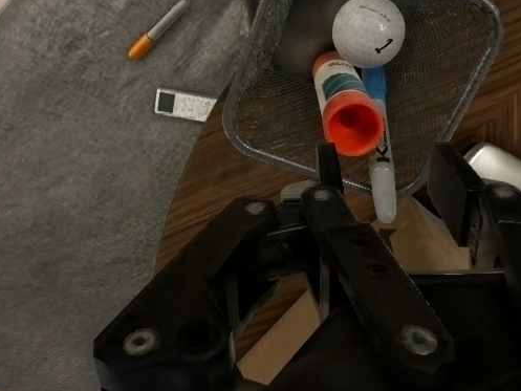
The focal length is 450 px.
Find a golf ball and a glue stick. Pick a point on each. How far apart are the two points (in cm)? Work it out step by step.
Golf ball: at (359, 25), depth ~ 24.9 cm
Glue stick: at (341, 98), depth ~ 20.7 cm
Gap across the image ~ 4.6 cm
Depth gap = 24.9 - 20.7 = 4.2 cm
Distance = sqrt(gap across the image**2 + depth gap**2) = sqrt(4.6**2 + 4.2**2) = 6.2 cm
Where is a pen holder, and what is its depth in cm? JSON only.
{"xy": [313, 40], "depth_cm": 29.2}
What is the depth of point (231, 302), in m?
0.10
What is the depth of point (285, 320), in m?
0.38
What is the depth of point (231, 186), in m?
0.34
